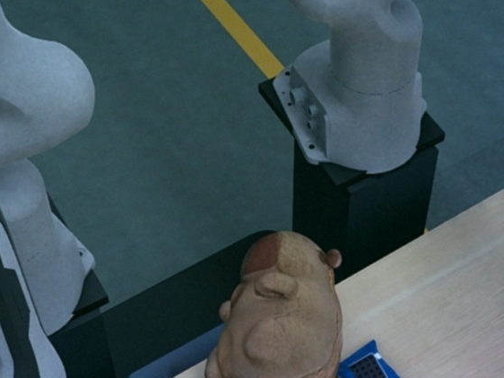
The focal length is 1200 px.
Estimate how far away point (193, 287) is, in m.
2.252
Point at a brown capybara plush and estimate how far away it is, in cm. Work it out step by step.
Position in the image: (298, 277)
Opposite edges: (221, 304), (339, 304)
Apparent size = 339 − 221 = 118 px
Actual size ≈ 14.1 cm
Distance = focal length × actual size ÷ apparent size = 1200 × 14.1 ÷ 118 = 143.4 cm
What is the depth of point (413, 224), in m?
1.719
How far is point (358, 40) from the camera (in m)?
1.384
